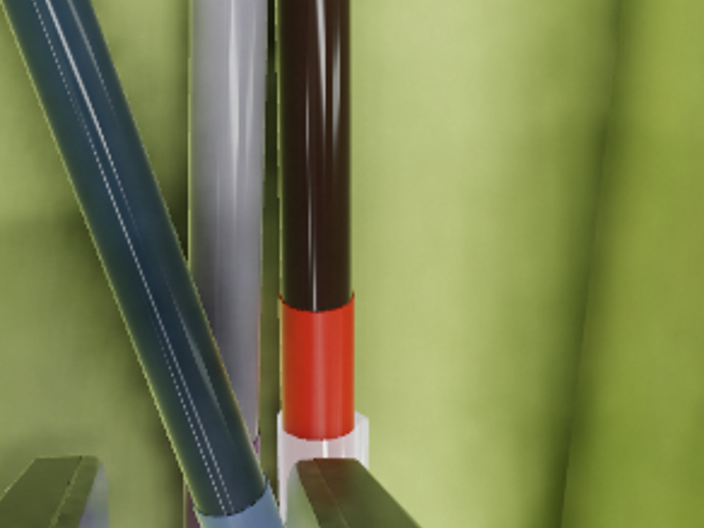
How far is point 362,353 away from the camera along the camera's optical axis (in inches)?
8.08

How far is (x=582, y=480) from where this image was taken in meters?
0.246

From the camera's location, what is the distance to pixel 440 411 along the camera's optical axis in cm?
22.1

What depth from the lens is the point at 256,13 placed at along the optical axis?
160 millimetres

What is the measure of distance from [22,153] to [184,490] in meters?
0.051

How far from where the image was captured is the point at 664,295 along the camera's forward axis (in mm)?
224

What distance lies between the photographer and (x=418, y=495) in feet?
0.735

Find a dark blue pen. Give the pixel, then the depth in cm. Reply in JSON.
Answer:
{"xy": [56, 10], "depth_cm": 14.1}

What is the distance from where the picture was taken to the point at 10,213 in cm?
16.0

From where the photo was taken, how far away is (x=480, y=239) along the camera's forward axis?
21.4 cm

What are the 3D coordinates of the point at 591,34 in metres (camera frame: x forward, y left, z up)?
(0.215, -0.033, 0.032)

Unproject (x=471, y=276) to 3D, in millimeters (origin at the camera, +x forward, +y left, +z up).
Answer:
(215, -17, -2)

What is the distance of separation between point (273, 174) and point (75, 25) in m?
0.046

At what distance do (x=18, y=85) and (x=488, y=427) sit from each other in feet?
0.337
